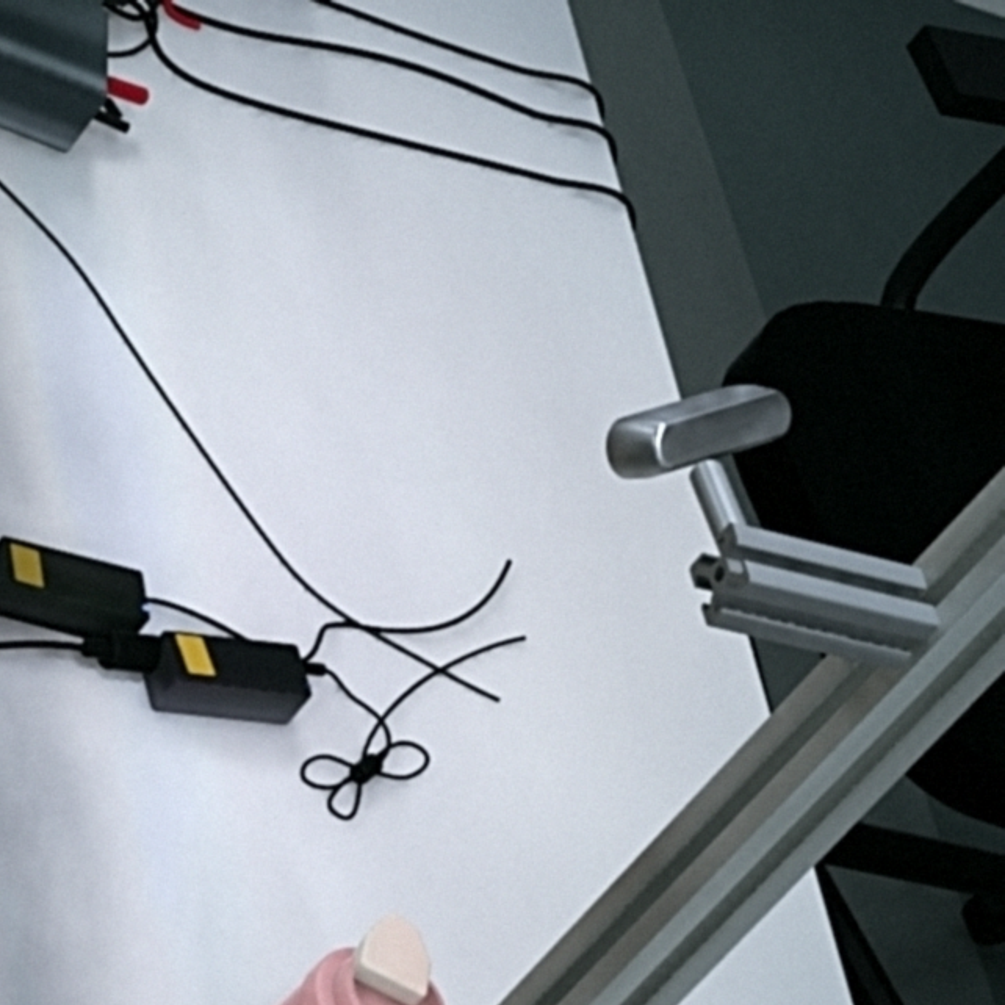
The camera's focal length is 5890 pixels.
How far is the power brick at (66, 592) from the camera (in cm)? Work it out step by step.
True size ≈ 4.8 cm
Edges: (56, 632), (76, 554)
Size in the image = √((76 - 56)² + (632 - 554)²) = 81 px
Depth = focal length · true size / size in the image = 5890 · 4.8 / 81 = 349.0 cm
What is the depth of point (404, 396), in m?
3.780
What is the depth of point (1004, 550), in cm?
226.0
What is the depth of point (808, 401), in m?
4.456
